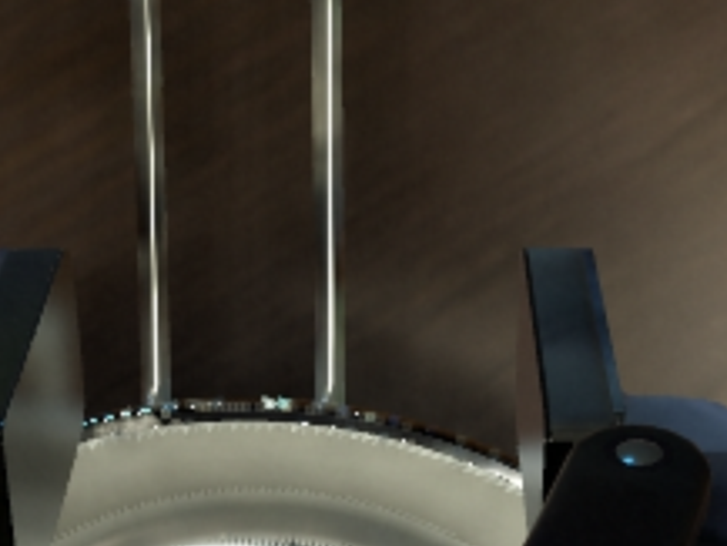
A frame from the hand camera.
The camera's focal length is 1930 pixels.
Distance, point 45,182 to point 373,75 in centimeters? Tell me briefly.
4.2cm or so.
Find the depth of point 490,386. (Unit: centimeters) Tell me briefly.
It's about 24.1cm away.
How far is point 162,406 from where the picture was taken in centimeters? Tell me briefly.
I'd estimate 21.7cm.
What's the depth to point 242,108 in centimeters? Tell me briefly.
Point 242,108 sits about 23.3cm away.
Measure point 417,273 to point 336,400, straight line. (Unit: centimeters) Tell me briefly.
Around 2.6cm.
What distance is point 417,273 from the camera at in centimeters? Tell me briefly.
Estimated at 23.8cm.
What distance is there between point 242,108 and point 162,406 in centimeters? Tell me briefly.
Somewhere around 3.9cm.
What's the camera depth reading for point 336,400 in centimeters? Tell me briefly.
Maybe 21.9cm.
